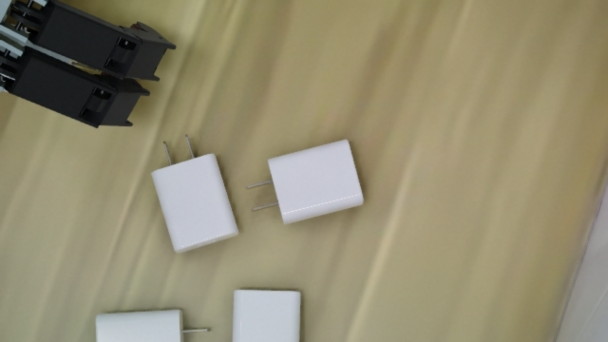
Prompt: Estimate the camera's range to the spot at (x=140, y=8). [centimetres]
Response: The spot at (x=140, y=8) sits 89.0cm from the camera.

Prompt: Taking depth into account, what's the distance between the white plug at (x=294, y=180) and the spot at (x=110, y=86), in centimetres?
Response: Straight-line distance, the white plug at (x=294, y=180) to the spot at (x=110, y=86): 14.5cm.

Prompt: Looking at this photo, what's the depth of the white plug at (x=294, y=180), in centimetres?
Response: The white plug at (x=294, y=180) sits 85.4cm from the camera.

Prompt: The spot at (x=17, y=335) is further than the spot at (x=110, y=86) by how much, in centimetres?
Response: The distance from the camera to the spot at (x=17, y=335) exceeds that to the spot at (x=110, y=86) by 12.0cm.

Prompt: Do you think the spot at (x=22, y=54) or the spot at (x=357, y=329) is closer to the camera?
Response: Looking at the spot at (x=22, y=54) and the spot at (x=357, y=329), the camera sits closer to the spot at (x=22, y=54).

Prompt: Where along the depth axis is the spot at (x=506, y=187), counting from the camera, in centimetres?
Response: The spot at (x=506, y=187) appears at a camera distance of 87.6cm.

